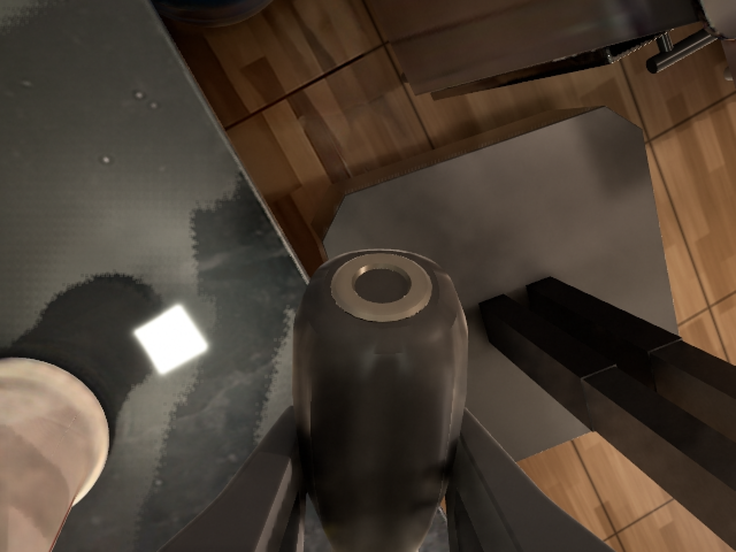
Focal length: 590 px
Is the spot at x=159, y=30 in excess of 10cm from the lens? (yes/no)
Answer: Yes
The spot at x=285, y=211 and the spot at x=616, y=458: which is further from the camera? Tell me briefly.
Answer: The spot at x=616, y=458 is the farther one.
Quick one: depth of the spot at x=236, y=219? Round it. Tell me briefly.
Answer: Maybe 22cm.
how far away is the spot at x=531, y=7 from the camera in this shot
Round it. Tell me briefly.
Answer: Maybe 58cm.
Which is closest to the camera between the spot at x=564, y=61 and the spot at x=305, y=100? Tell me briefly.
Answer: That's the spot at x=564, y=61.
